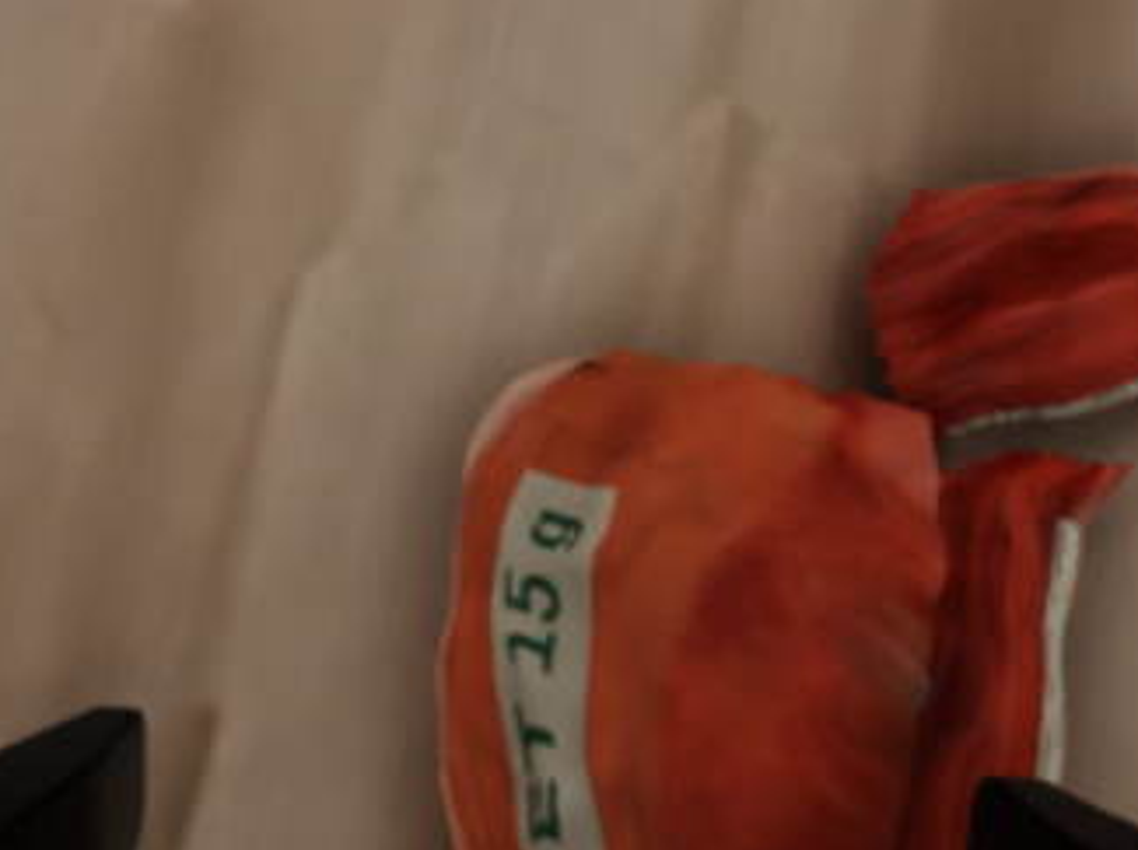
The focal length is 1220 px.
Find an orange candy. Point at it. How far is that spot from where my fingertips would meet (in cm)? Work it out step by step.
Where the fingertips would meet: pixel (535, 787), depth: about 10.3 cm
Orange candy: pixel (674, 725), depth: about 9.9 cm
Forward = object depth - fingertip depth = 9.9 - 10.3 = -0.4 cm
Right of the fingertips: about 1.1 cm
Down from the fingertips: about -0.7 cm
Total distance = sqrt(forward^2 + right^2 + down^2) = sqrt((-0.4)^2 + 1.1^2 + (-0.7)^2) = 1.4 cm
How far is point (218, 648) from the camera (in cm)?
13.9
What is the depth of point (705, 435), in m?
0.106
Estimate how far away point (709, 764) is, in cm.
9.8
